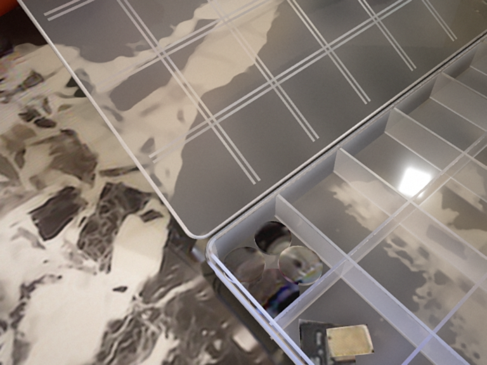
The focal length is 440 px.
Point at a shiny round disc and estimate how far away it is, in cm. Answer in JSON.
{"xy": [304, 262], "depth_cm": 15.5}
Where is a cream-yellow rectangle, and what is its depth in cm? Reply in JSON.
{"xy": [345, 336], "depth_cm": 13.8}
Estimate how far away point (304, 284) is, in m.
0.149
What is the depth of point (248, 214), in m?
0.154
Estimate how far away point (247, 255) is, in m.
0.157
